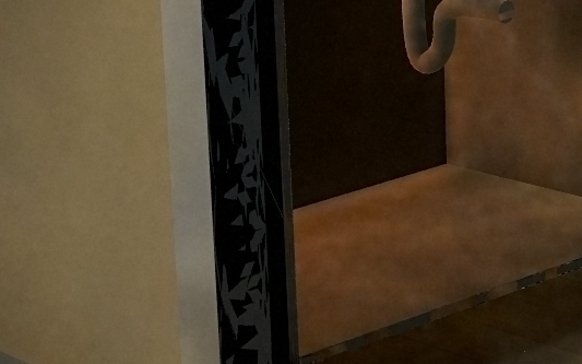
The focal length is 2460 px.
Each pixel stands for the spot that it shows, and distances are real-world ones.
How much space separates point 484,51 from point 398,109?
0.583ft

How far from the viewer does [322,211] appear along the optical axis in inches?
159.70

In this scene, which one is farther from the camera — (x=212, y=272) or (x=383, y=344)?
(x=383, y=344)

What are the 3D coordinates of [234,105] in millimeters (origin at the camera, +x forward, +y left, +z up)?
(3357, 78, 104)

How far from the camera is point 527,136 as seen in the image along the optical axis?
13.578 feet

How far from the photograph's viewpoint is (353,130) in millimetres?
4138

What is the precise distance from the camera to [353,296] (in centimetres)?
363.4

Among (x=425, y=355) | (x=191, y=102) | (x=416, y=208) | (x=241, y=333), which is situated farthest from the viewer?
(x=416, y=208)

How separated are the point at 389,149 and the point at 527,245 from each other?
44.9cm

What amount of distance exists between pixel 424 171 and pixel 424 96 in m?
0.130

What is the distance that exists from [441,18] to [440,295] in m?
0.411

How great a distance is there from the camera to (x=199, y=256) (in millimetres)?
3284

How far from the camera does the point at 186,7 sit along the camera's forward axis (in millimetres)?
3188

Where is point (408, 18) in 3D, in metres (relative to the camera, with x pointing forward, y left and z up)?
(3.688, -0.177, 0.246)

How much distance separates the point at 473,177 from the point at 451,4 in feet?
2.143

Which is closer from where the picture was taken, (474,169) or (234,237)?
(234,237)

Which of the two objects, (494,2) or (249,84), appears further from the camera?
(494,2)

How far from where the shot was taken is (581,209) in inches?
157.75

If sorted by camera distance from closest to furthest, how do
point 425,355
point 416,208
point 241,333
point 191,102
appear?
1. point 191,102
2. point 241,333
3. point 425,355
4. point 416,208

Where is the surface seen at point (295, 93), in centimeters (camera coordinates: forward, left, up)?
(403.4, -0.7, 14.5)

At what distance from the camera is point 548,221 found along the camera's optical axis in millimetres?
3951

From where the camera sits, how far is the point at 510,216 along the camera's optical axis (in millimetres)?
3983

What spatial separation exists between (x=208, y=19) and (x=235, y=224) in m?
0.295
